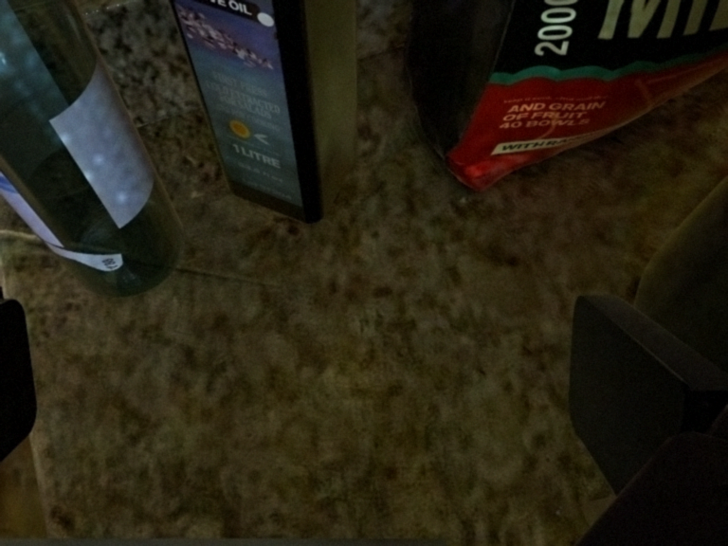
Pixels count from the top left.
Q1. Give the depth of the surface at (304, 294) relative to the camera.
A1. 42.5 cm

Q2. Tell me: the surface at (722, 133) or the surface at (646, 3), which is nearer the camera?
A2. The surface at (646, 3)

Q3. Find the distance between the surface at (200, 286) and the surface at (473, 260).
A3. 17.9 cm

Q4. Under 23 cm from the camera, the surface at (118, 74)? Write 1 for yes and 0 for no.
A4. 0

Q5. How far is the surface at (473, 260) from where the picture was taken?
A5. 43.7 cm

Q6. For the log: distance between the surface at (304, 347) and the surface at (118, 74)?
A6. 22.0 cm

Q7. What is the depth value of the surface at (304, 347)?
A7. 40.9 cm

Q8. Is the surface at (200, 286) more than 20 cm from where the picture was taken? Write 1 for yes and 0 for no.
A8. 1

